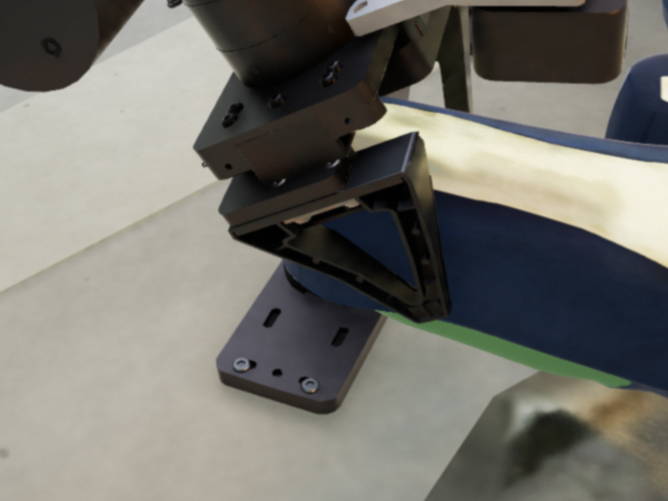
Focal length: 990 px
At what distance from the camera does pixel (x=510, y=401) appear? In cm, please.

42.6

Does the gap between the lens and pixel (x=268, y=234) exceed 20 cm? Answer yes or no.

Yes.

what depth is pixel (x=389, y=238) at
In cm, please.

33.8

Give me the depth of pixel (x=328, y=240). In cm, please.

33.5

From the camera's point of view, is pixel (x=337, y=309) or pixel (x=627, y=171) farther away?

pixel (x=337, y=309)

For this image, determine the depth of pixel (x=391, y=289). In cm, please.

34.4

Report the point-to-point distance between pixel (x=337, y=309) and pixel (x=328, y=240). In cm, please.

21.0

Estimate how far pixel (x=391, y=289) lies from pixel (x=268, y=234) in the physical scene. In cm, please.

4.8

